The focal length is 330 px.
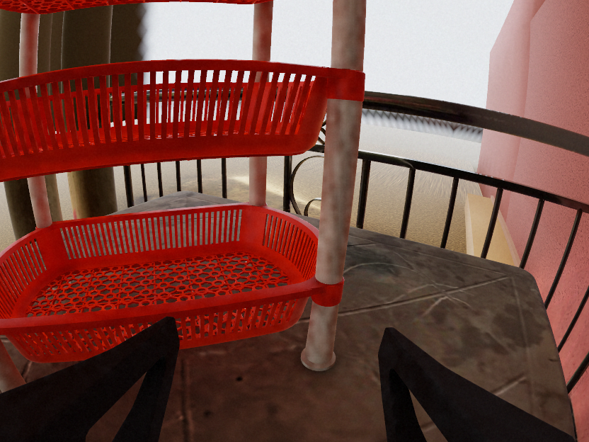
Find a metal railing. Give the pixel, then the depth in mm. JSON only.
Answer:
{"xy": [465, 175], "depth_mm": 735}

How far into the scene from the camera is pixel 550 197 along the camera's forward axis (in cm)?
63.8

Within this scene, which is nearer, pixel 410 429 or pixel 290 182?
pixel 410 429

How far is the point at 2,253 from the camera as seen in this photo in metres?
0.244

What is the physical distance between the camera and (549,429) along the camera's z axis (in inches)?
1.59

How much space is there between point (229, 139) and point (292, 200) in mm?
797

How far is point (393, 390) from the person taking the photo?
93 mm

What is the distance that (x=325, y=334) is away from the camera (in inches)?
10.40

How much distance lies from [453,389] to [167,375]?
88 millimetres

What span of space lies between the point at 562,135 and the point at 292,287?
76.1 centimetres

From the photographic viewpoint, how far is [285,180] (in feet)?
3.212

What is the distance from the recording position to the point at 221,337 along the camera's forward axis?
0.251 metres

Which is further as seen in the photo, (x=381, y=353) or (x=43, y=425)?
(x=381, y=353)

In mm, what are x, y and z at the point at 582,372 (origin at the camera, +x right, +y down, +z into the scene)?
(926, 471, 667)

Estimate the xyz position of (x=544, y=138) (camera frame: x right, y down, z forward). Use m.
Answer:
(0.595, -0.200, 0.597)

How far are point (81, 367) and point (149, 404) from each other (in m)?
0.034

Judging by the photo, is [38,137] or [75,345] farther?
[38,137]

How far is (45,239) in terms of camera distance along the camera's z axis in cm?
31.3
